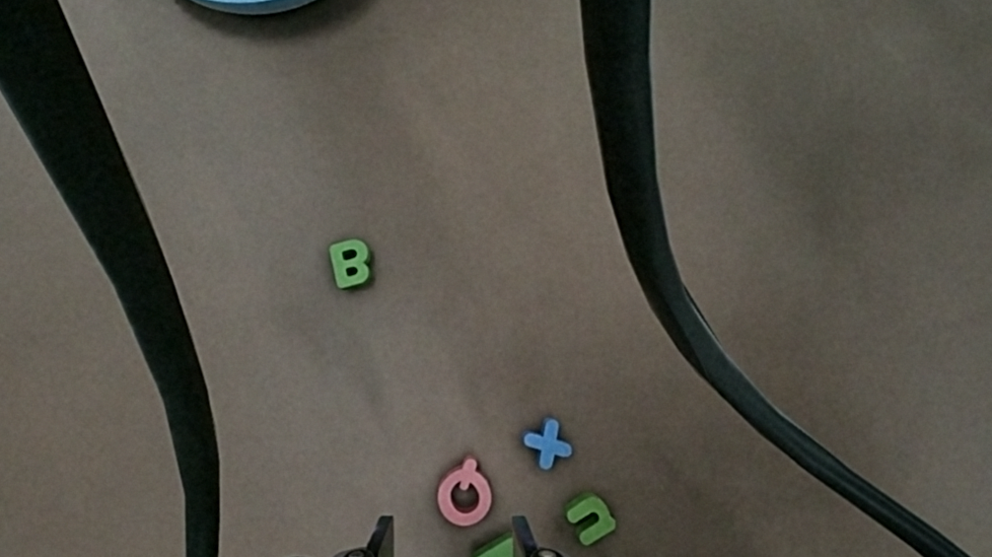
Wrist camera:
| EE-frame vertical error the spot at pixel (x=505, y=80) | Up: 29.0 cm |
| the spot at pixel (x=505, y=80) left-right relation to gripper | Right |
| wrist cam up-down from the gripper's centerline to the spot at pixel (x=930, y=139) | Up: 24.3 cm |
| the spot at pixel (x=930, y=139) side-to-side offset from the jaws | Right: 35.3 cm |
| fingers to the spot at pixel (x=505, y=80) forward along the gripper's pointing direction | 5.6 cm |
